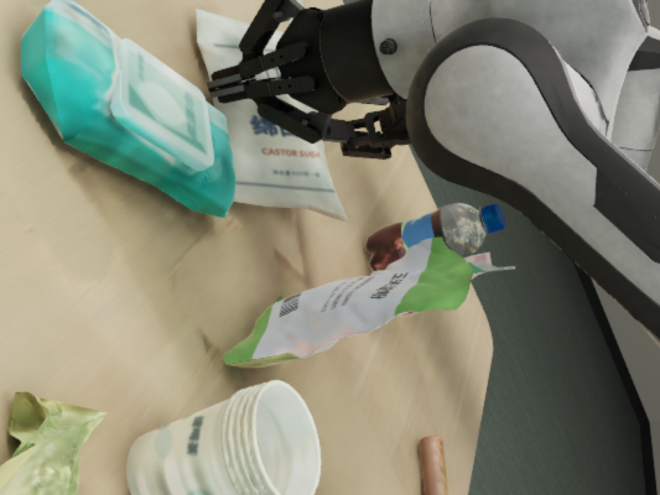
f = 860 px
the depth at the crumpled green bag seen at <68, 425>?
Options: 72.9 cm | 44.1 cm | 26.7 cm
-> 44.1 cm
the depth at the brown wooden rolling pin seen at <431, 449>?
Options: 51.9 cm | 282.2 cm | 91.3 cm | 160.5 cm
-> 91.3 cm
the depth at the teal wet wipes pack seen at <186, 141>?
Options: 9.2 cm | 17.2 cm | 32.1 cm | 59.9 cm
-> 59.9 cm
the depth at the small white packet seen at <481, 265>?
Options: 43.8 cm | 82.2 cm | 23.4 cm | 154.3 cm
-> 82.2 cm
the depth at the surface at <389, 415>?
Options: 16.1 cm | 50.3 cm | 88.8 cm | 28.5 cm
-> 88.8 cm
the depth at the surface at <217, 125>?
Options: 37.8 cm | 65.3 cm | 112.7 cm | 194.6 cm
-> 65.3 cm
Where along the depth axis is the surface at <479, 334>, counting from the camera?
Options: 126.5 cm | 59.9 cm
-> 126.5 cm
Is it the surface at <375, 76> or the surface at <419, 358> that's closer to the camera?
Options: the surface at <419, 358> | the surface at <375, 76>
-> the surface at <375, 76>
